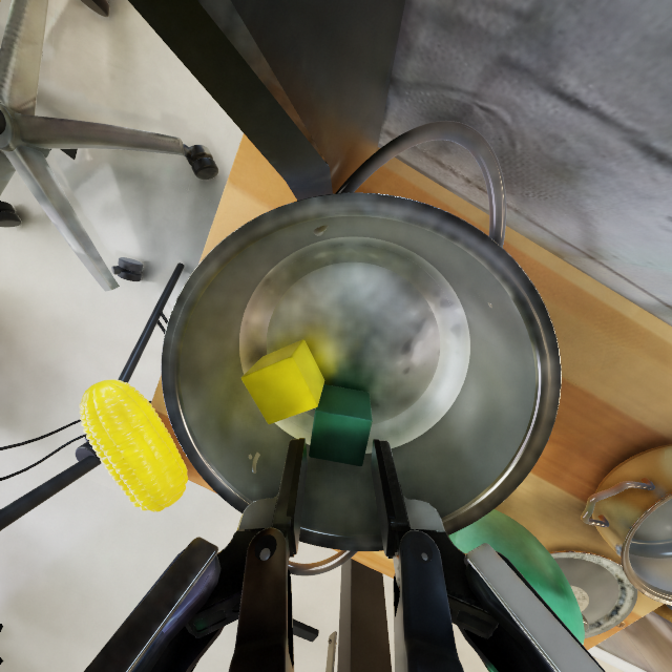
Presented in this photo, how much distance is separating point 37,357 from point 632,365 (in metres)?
1.408

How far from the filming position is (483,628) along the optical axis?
6.9cm

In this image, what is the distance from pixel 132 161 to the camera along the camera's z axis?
2.147 feet

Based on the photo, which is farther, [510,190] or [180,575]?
[510,190]

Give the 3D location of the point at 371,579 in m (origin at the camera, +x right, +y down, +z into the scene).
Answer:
(0.076, 0.528, 0.530)

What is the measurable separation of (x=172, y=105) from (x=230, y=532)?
57.44 inches

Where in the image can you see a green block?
(338, 433)

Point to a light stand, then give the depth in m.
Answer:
(85,457), 0.403 m

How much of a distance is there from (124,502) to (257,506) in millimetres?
1414

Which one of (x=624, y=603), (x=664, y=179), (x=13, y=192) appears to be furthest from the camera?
(x=13, y=192)

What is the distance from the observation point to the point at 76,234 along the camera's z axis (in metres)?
0.575

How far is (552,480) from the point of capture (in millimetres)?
159

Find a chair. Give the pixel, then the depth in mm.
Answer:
[16, 61], 483 mm

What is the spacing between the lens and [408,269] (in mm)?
127

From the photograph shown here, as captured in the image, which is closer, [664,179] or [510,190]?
[664,179]

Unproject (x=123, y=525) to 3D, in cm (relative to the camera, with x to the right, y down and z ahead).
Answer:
(-92.4, 82.4, 106.0)

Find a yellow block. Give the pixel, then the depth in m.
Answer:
(275, 380), 0.118 m

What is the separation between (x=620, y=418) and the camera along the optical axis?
0.471 ft

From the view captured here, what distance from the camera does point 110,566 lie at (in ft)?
3.761

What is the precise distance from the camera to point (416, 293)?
0.431ft

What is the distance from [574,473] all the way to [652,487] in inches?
1.27
